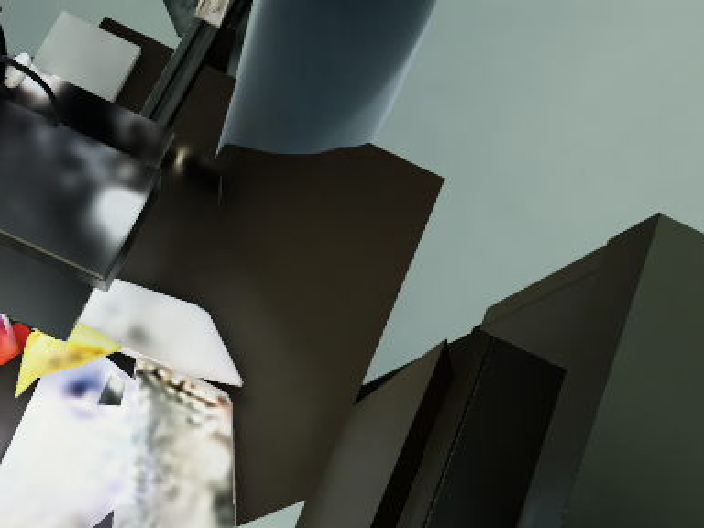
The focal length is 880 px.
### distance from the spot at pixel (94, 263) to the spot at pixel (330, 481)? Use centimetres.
~34.9cm

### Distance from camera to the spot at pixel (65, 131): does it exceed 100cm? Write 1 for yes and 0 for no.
0

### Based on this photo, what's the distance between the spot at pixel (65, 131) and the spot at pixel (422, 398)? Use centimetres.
~29.5cm

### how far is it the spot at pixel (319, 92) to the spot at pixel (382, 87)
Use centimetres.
~8.3cm

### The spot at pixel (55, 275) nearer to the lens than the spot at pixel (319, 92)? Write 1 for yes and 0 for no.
0

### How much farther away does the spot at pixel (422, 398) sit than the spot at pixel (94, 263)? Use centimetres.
~8.6cm

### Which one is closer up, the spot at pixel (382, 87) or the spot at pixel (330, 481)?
the spot at pixel (382, 87)

